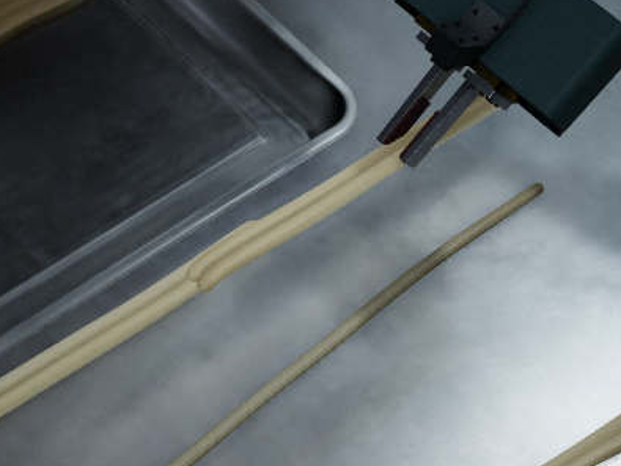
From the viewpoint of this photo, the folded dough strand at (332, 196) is eighty-nine centimetres away.
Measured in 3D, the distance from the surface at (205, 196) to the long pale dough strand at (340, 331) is fifteen centimetres.
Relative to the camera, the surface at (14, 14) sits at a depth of one hundred eight centimetres.
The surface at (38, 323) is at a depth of eighty-nine centimetres.
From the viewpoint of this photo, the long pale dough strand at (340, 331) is ninety-five centimetres away.
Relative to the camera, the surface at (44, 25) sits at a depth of one hundred nine centimetres.
